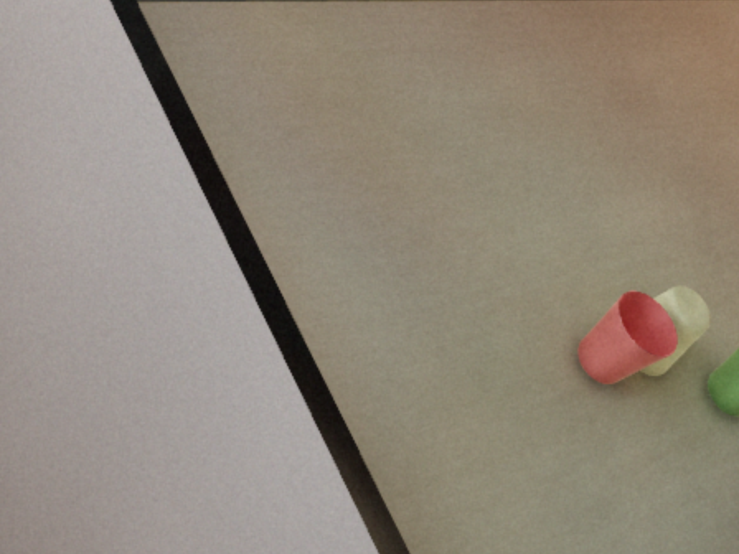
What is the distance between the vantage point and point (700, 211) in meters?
1.642

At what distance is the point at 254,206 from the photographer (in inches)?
48.87

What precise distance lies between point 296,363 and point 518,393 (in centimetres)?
29.9

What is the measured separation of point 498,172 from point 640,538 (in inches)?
16.95

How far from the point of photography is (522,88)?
1.580m

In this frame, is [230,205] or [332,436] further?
[230,205]

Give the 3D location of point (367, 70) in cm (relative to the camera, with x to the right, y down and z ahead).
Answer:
(-0.3, -22.7, 144.1)

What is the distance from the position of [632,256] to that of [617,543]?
38.4 centimetres

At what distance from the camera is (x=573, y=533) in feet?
4.050

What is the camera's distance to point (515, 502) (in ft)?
3.993

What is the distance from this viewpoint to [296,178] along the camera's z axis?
4.235 feet

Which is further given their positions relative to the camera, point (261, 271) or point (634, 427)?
point (634, 427)

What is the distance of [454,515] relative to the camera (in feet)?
3.840

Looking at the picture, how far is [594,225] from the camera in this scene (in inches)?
59.43

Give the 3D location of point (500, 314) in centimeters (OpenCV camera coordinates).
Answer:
(13.3, 3.8, 134.3)

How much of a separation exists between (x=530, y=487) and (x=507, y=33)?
0.633 metres

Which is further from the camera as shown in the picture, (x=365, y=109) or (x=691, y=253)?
(x=691, y=253)

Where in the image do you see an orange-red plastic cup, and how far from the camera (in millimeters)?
(624, 353), 1314 millimeters
